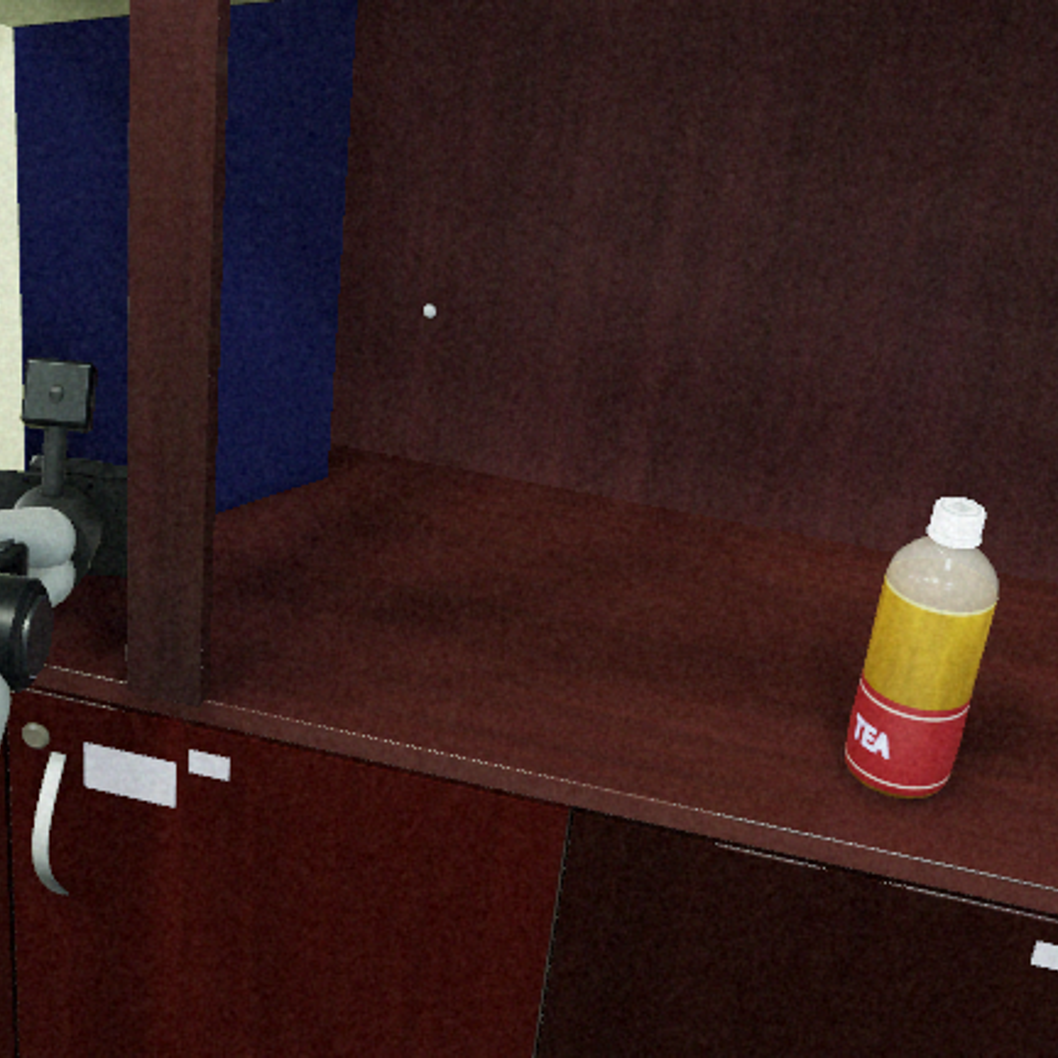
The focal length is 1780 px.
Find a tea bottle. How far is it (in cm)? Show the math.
Location: (904, 686)
Endpoints: (867, 655), (974, 682)
Apparent size = √((974 − 867)² + (682 − 655)²) = 110 px
Physical size ≈ 6.4 cm
Distance = focal length × physical size / apparent size = 1780 × 6.4 / 110 = 103.6 cm
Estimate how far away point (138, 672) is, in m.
1.107
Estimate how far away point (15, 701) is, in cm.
115.2
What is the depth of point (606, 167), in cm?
130.3
